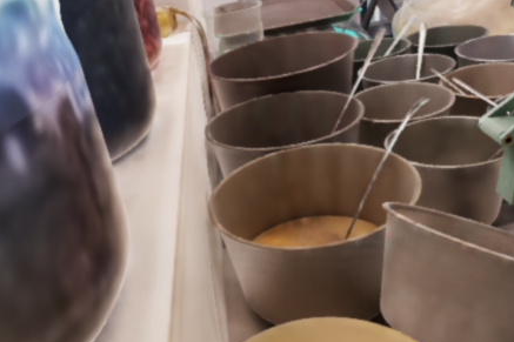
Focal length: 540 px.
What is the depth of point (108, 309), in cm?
22.7
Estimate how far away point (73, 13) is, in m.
0.335
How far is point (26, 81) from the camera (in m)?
0.177
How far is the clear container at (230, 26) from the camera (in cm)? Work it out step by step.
Physical span ≈ 9.6 cm
Endpoints: (207, 33), (260, 19)
Span in the image = √((260 - 207)² + (33 - 19)²) = 55 px
Distance = focal length · physical span / span in the image = 540 · 9.6 / 55 = 94.3 cm
